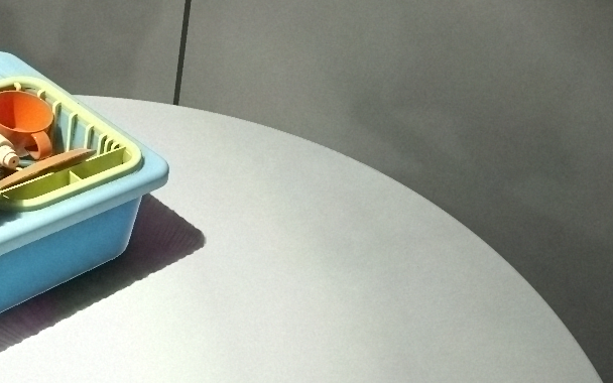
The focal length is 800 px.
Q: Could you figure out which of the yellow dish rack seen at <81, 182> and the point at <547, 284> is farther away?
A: The point at <547, 284> is the more distant one.
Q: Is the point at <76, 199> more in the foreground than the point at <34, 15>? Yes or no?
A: Yes.
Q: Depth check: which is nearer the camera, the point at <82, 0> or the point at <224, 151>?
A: It looks like the point at <224, 151> is nearer.
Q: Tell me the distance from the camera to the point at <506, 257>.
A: The camera is 132.1 cm from the point at <506, 257>.
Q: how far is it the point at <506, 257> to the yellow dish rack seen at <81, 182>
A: That's roughly 83.9 cm.
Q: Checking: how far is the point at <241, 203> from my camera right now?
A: It's roughly 86.8 cm from the lens.
